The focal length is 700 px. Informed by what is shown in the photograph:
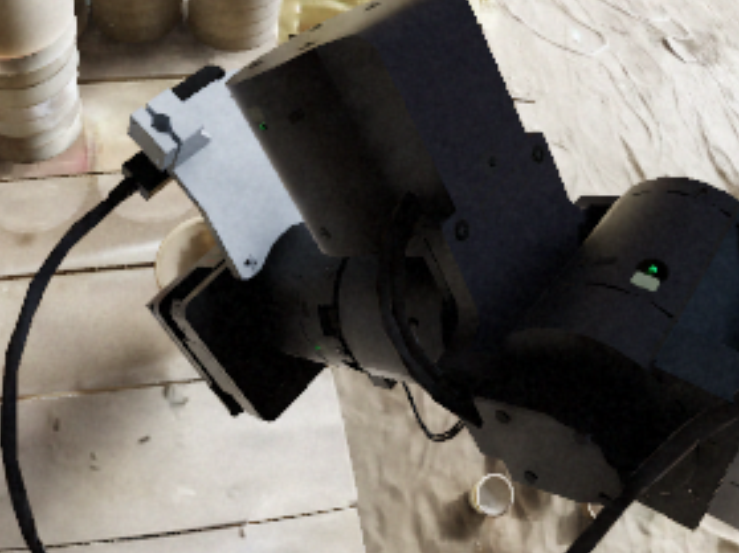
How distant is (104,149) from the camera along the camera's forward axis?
43.5cm

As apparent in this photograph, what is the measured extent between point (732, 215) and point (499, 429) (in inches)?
3.20

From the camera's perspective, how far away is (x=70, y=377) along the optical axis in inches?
14.55

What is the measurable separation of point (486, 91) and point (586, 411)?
84 millimetres

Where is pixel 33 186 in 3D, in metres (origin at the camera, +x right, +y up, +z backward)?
(-0.214, 0.059, -0.411)

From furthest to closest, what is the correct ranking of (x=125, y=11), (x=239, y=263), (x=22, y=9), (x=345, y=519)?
(x=125, y=11)
(x=345, y=519)
(x=22, y=9)
(x=239, y=263)

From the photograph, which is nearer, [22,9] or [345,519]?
[22,9]

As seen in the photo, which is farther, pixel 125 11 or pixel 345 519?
pixel 125 11

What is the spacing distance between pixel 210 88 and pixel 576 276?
0.559ft

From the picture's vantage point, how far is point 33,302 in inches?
8.94

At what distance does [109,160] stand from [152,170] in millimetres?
197

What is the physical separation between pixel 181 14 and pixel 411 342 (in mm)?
418

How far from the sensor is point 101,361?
0.378m

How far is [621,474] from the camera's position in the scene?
5.59 inches

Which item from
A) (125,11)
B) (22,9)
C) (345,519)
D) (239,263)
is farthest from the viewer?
(125,11)

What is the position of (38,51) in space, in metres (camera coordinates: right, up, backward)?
(-0.181, 0.126, -0.344)

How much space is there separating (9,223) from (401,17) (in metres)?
0.333

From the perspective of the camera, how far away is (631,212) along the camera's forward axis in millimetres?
173

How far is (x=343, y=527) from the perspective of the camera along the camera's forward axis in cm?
37.5

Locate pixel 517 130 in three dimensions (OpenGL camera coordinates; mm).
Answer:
(40, 39, -184)

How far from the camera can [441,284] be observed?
19.4cm

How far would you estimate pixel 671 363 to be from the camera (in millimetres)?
134

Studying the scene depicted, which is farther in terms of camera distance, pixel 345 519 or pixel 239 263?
pixel 345 519
